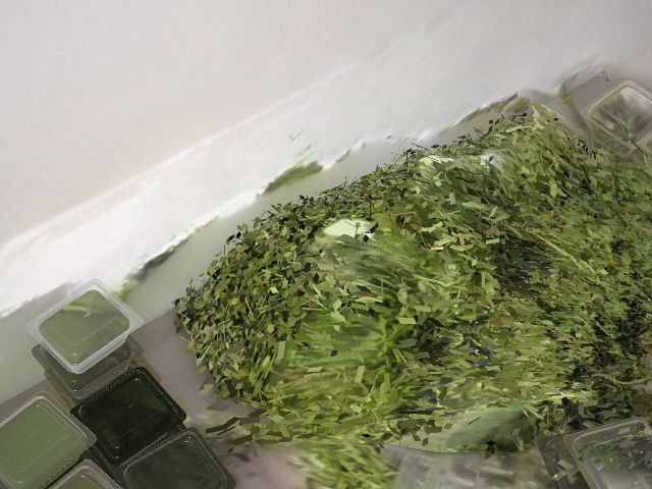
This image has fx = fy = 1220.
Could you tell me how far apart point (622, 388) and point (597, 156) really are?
about 0.45 metres
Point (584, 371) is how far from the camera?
about 1.77 metres
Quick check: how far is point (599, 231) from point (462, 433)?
about 0.39 metres
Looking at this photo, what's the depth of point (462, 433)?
about 1.74 metres
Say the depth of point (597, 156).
about 2.08 metres
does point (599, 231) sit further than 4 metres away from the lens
nope
